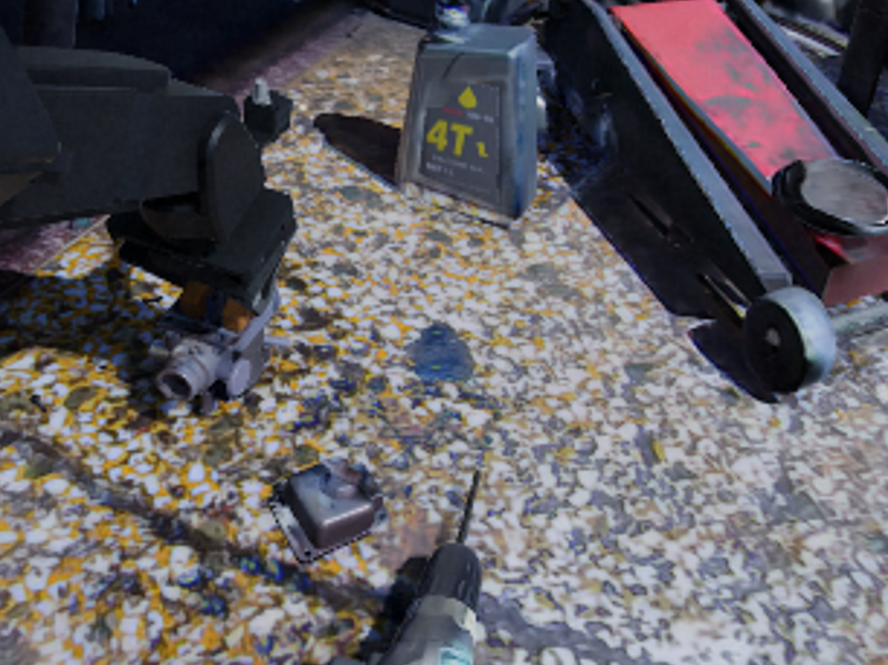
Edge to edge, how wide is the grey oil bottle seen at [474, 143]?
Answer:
Approximately 11.6 centimetres
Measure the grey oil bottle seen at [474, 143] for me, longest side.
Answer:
Approximately 17.7 centimetres
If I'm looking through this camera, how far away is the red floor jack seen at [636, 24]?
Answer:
Approximately 113.3 centimetres
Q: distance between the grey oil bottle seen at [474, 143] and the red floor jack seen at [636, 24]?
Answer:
Approximately 23.6 centimetres
